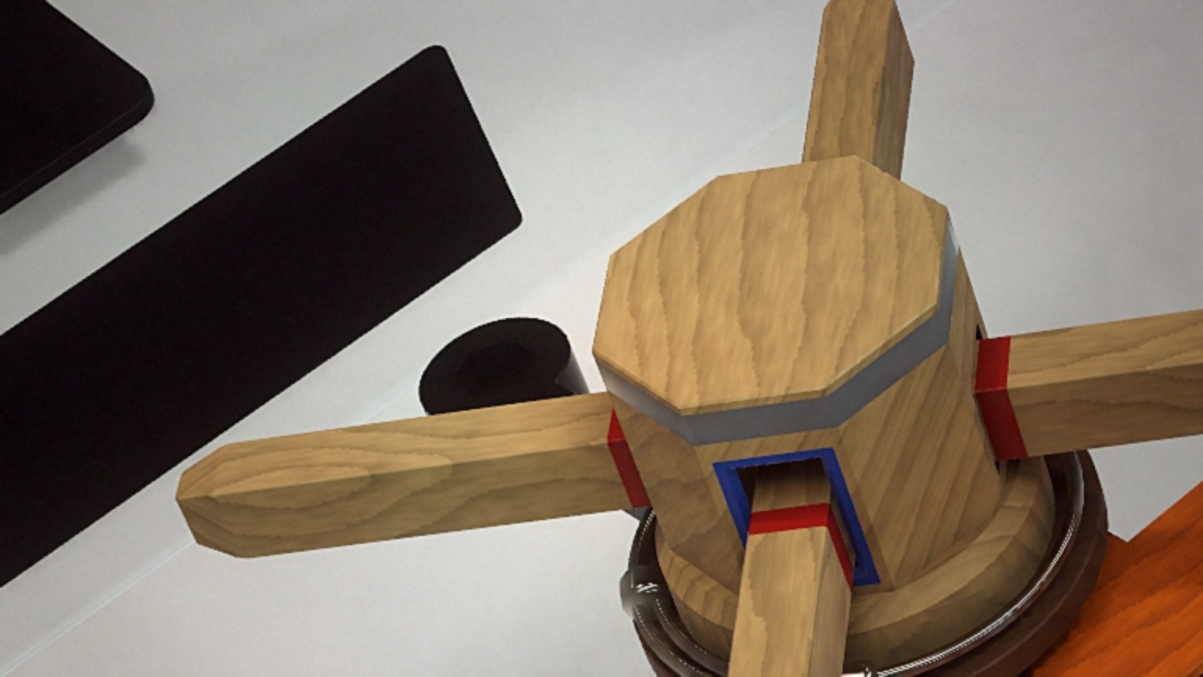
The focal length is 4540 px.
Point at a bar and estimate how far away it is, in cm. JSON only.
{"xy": [251, 478], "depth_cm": 58.0}
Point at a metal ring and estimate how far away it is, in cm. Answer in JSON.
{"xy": [649, 605], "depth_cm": 57.6}
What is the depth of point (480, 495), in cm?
57.4
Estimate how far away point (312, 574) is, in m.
0.794
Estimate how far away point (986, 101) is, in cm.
84.0
